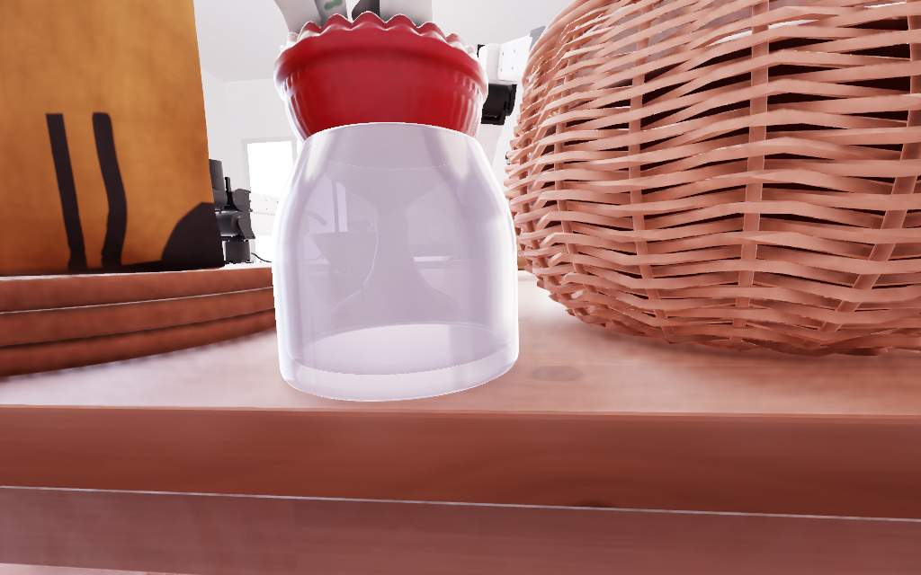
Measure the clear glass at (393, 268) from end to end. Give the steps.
True size ≈ 6.9 cm
Edges: (390, 122), (397, 400)
Size in pixels = √((397 - 390)² + (400 - 122)²) = 278 px
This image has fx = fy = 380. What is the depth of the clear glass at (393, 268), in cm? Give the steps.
Distance from the camera = focal length × true size / size in pixels = 380 × 6.9 / 278 = 9.4 cm
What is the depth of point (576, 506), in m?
0.086
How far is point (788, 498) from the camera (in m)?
0.081
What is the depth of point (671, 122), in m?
0.102
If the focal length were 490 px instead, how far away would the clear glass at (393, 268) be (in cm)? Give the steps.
Distance from the camera = focal length × true size / size in pixels = 490 × 6.9 / 278 = 12.2 cm
